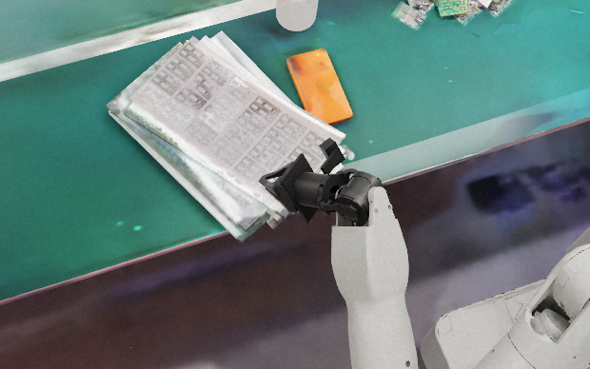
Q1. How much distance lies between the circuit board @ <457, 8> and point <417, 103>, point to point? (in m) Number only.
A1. 0.24

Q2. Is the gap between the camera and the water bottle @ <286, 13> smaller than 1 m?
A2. no

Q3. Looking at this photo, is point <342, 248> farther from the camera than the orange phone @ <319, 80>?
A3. no

